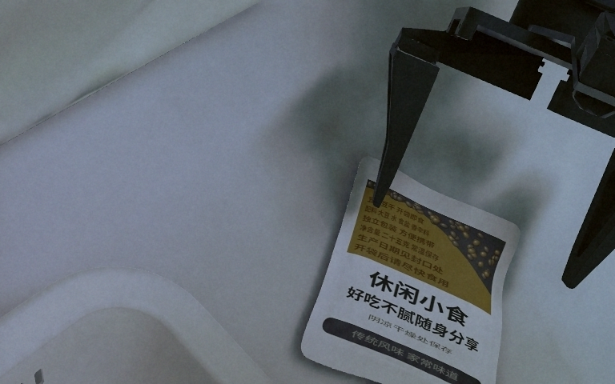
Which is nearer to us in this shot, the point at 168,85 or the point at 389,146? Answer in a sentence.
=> Weighing the point at 168,85 against the point at 389,146 for camera distance, the nearer is the point at 389,146.
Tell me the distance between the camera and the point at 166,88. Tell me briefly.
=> The point at 166,88 sits 17.8 in from the camera.
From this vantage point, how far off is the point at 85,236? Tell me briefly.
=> The depth of the point at 85,236 is 15.7 in.
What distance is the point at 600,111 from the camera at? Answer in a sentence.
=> The distance between the lens and the point at 600,111 is 12.4 in.
